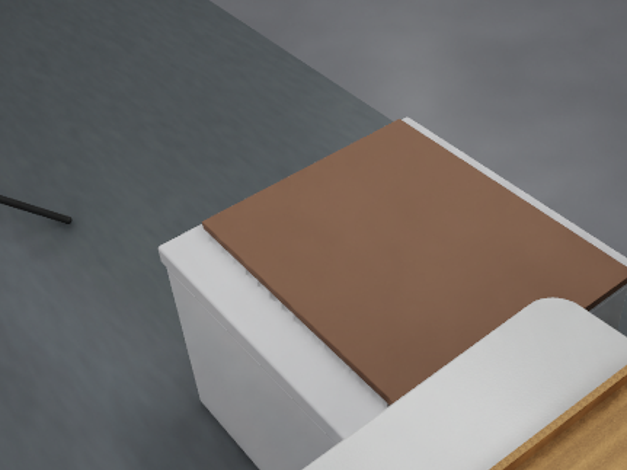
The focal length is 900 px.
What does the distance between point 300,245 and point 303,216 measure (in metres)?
0.076

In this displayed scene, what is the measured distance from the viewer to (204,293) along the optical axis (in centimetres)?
152.2

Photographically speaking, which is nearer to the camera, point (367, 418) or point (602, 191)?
point (367, 418)

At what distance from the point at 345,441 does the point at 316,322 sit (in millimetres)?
553

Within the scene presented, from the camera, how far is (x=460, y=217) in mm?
1589

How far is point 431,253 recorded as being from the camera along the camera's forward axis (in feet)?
5.008

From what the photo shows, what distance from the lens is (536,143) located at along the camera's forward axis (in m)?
2.493

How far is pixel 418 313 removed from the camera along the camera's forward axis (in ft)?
4.686

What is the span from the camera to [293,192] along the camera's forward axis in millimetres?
1672

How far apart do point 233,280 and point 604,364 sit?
75.3 cm

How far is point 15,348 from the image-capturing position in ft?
6.784

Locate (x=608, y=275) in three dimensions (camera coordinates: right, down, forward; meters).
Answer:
(0.482, 0.066, 1.459)

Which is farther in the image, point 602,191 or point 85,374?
point 602,191

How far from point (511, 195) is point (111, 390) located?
953 mm

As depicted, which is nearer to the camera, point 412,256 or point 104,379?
point 412,256

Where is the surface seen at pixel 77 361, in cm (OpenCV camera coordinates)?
(-52.5, 28.2, 202.5)

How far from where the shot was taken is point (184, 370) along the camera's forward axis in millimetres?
1984
